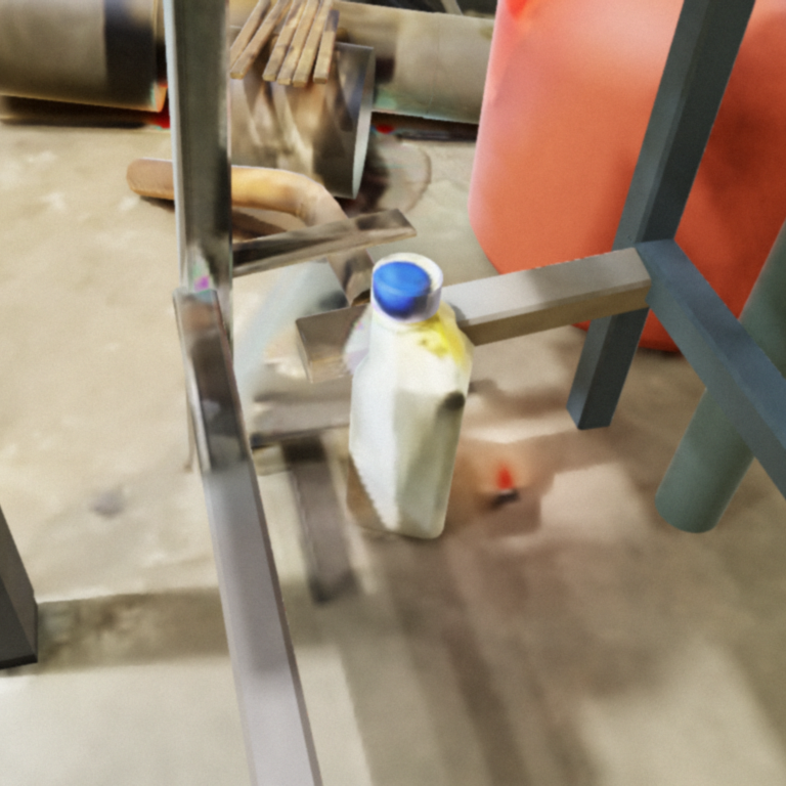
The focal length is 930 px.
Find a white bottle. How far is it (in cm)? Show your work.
Pixel: (410, 430)
Edges: (352, 384), (465, 404)
Apparent size = √((465 - 352)² + (404 - 384)²) = 115 px
Actual size ≈ 6.5 cm
Depth = focal length × actual size / apparent size = 930 × 6.5 / 115 = 52.6 cm
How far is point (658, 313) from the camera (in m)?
0.56
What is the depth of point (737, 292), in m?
0.71
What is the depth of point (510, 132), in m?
0.72
